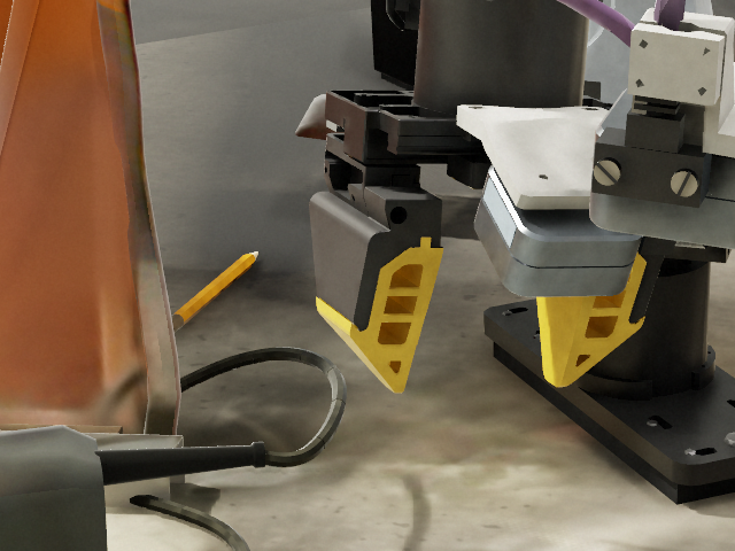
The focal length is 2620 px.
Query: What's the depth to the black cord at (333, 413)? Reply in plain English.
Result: 1103 millimeters from the camera.
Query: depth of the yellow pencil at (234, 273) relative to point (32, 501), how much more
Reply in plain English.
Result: Depth difference is 352 millimeters.
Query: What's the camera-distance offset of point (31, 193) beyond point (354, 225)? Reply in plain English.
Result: The gap is 296 millimeters.
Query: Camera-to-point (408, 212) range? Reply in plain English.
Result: It's about 851 millimeters away.
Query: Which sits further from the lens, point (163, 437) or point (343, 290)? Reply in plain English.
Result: Point (163, 437), I'd say.
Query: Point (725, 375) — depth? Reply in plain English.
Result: Close to 1207 millimeters.
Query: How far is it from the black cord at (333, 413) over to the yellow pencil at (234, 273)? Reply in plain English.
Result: They're about 290 millimeters apart.
